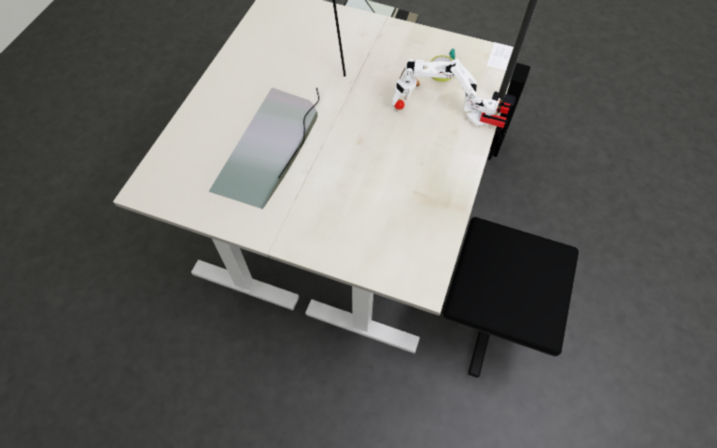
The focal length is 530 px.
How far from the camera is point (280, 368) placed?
2222 millimetres

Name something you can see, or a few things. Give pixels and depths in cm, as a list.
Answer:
- flat rectangular panel (268,159): 184.8 cm

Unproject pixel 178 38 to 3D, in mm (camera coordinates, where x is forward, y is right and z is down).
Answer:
(3221, -1099, -1133)

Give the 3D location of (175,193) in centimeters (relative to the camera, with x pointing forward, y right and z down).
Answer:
(177.6, -61.5, -10.2)

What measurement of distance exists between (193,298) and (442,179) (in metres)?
1.273

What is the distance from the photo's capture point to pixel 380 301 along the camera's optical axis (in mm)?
2373

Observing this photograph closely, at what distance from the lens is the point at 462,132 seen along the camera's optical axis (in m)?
1.916

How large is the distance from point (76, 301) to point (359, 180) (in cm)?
147.7

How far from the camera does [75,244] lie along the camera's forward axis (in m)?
2.511

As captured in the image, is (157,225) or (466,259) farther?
(157,225)

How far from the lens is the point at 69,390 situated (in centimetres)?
217.1

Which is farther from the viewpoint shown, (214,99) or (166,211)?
(214,99)

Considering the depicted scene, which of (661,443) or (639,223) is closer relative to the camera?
(661,443)

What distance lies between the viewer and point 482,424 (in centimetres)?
211.5

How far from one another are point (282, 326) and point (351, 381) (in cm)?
38.7

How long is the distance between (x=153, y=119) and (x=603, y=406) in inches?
102.86

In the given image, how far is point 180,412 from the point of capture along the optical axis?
213.1cm

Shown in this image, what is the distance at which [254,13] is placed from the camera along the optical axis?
223.3cm
